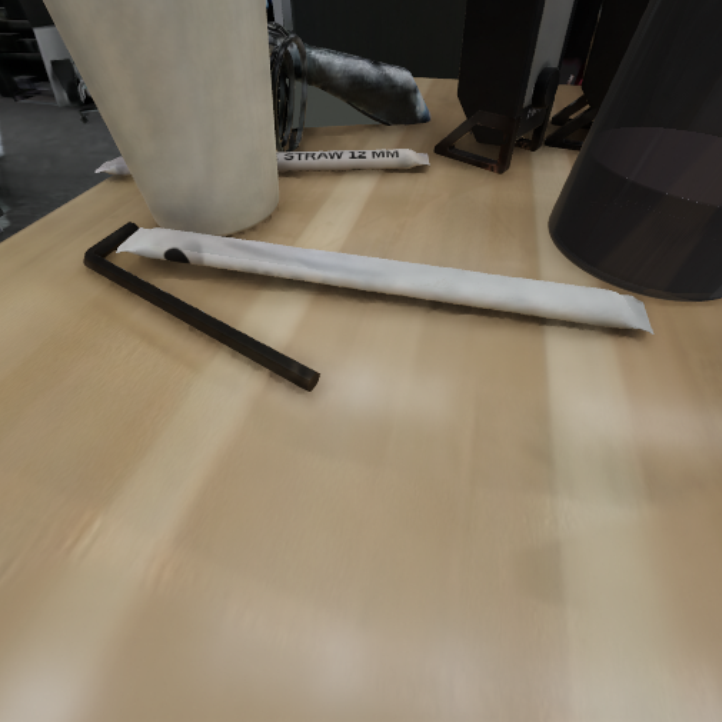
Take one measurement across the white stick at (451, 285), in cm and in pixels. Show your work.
Physical size: about 23.8 cm
Endpoints: (128, 238), (646, 314)
Apparent size = sqrt((646 - 128)^2 + (314 - 238)^2) = 524 px
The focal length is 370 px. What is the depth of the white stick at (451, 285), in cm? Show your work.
Distance = focal length * physical size / apparent size = 370 * 23.8 / 524 = 16.8 cm
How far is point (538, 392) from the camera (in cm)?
14.0
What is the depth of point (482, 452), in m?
0.124
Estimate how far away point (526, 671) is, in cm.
8.7
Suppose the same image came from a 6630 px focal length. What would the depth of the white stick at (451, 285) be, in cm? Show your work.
Distance = focal length * physical size / apparent size = 6630 * 23.8 / 524 = 301.1 cm
